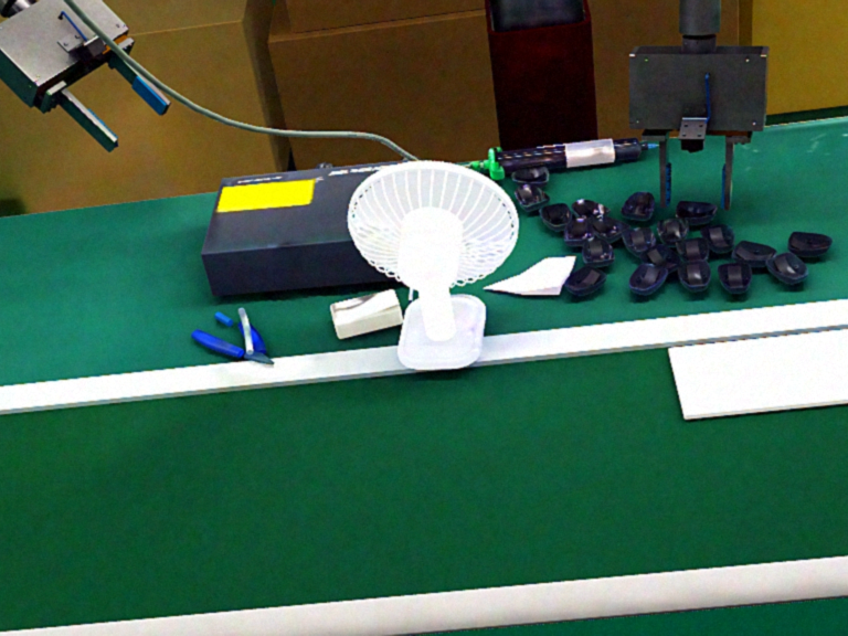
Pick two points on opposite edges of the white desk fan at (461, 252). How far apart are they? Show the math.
Actual size ≈ 13.9 cm
Edge pixels: (396, 278), (517, 231)
Size in pixels = √((517 - 396)² + (278 - 231)²) = 130 px
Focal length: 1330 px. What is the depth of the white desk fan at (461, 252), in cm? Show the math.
Depth = focal length × actual size / size in pixels = 1330 × 13.9 / 130 = 142.2 cm
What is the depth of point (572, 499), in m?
1.212
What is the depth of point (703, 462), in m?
1.225
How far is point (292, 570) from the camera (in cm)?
119.3
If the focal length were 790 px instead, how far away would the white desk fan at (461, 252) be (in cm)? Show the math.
Depth = focal length × actual size / size in pixels = 790 × 13.9 / 130 = 84.5 cm
